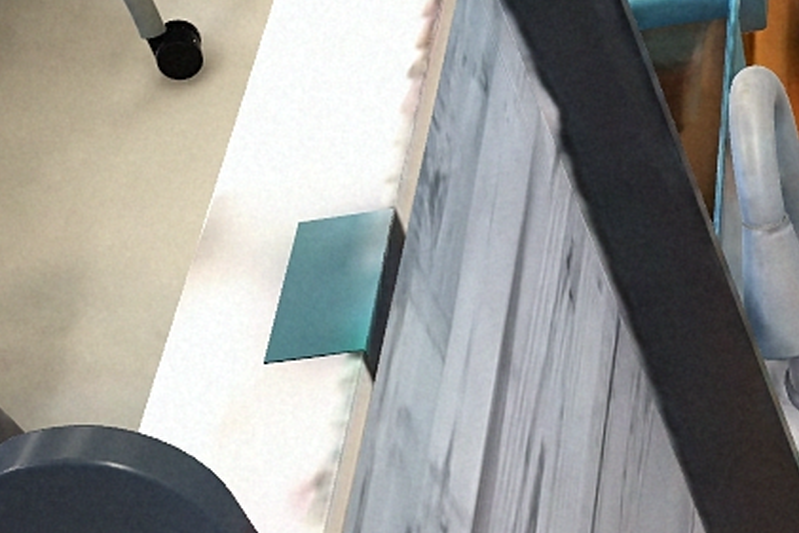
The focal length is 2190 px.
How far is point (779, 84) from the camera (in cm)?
94.1
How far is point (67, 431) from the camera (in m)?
0.383
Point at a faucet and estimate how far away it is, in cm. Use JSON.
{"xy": [777, 196], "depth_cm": 89.9}
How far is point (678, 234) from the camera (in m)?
0.788
